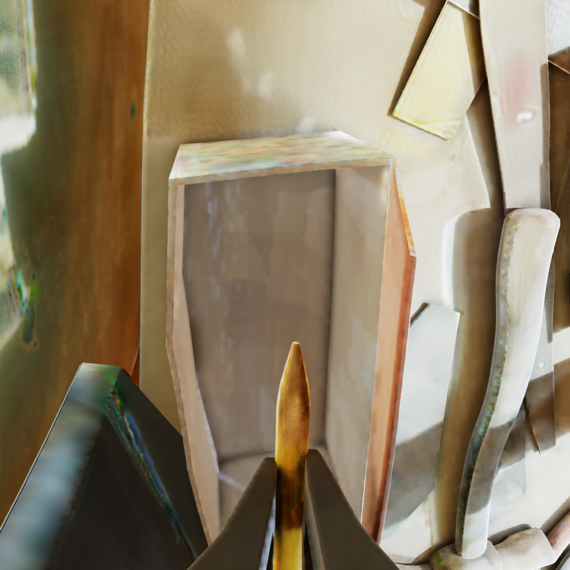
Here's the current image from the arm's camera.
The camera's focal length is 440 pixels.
The distance from the camera to the flat yellow rectangle at (453,66) comes out to 17.6cm.
The range from the camera to point (341,203) is 18.2cm.
Relative to point (377,384), point (76,447) is further back by 5.3cm.
